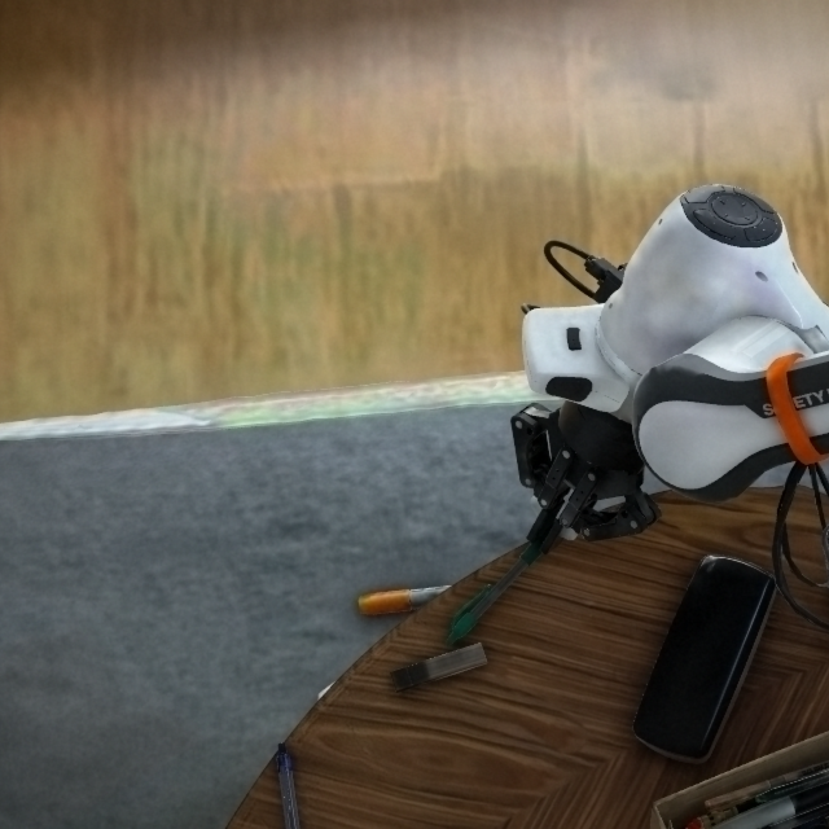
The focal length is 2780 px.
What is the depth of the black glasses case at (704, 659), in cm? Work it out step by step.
Real size ≈ 16.2 cm
Edge pixels: (665, 756), (744, 560)
Size in pixels = √((744 - 665)² + (756 - 560)²) = 211 px
Depth = focal length × real size / size in pixels = 2780 × 16.2 / 211 = 213.4 cm
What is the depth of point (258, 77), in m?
3.359
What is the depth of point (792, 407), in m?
1.739
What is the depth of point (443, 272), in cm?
326.1
